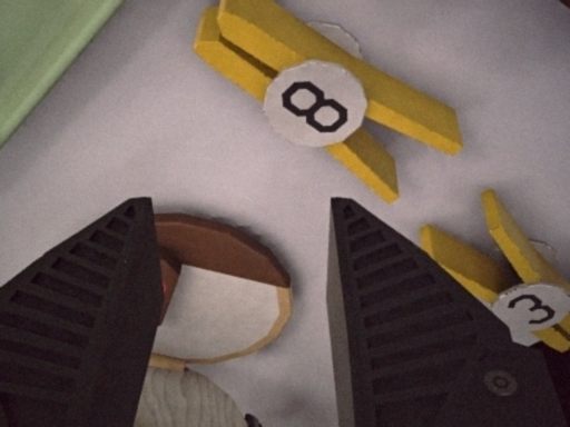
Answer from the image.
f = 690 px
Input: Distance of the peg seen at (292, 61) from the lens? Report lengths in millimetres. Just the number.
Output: 168
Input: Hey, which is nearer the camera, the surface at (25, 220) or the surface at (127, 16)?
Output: surface at (127, 16)
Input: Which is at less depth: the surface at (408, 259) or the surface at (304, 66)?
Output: surface at (408, 259)
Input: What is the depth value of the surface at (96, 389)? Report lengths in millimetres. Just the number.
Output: 99
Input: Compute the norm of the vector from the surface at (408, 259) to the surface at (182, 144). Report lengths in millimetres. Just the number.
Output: 110
